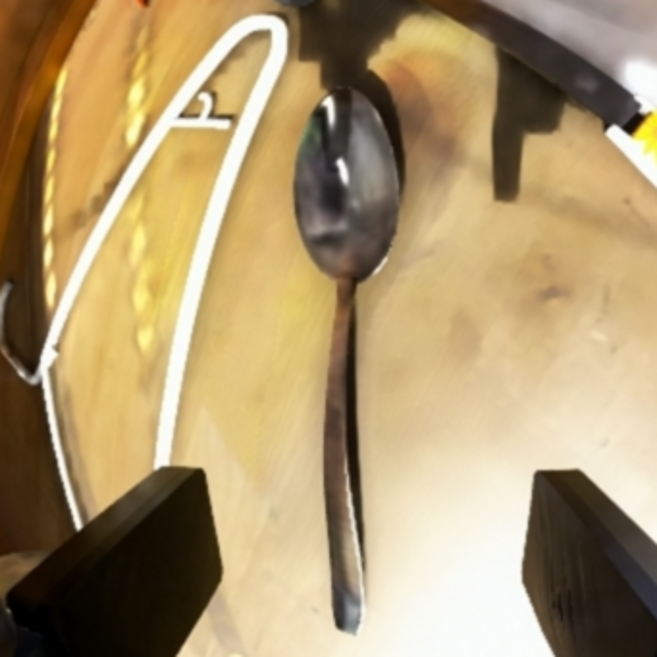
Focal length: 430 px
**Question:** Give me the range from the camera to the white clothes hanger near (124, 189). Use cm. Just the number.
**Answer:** 20.5

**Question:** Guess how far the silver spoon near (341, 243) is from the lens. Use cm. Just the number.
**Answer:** 14.9

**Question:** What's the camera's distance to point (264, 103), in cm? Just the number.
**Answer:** 16.6

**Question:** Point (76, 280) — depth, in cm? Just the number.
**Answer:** 22.7

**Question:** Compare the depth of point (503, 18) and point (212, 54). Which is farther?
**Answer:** point (212, 54)

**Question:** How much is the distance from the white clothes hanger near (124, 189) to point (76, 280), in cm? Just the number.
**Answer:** 6.3

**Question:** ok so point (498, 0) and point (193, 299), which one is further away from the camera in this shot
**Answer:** point (193, 299)

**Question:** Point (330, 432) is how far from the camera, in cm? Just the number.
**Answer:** 14.1

